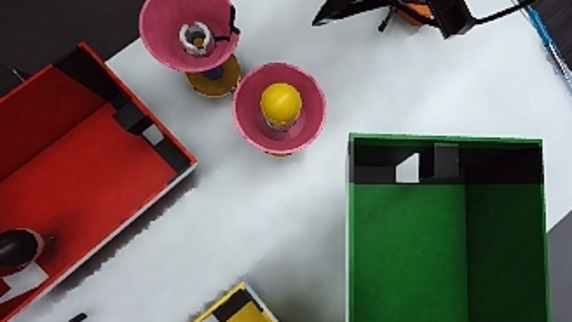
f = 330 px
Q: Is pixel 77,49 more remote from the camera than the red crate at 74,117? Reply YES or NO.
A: NO
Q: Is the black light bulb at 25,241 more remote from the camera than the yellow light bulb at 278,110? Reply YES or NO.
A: YES
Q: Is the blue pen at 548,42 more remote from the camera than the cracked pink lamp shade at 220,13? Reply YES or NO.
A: YES
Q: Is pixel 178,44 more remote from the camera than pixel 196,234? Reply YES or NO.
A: NO
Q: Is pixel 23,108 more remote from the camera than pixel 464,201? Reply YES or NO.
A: YES
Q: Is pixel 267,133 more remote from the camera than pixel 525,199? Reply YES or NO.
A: YES
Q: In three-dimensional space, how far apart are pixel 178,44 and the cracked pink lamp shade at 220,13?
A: about 4.2 centimeters
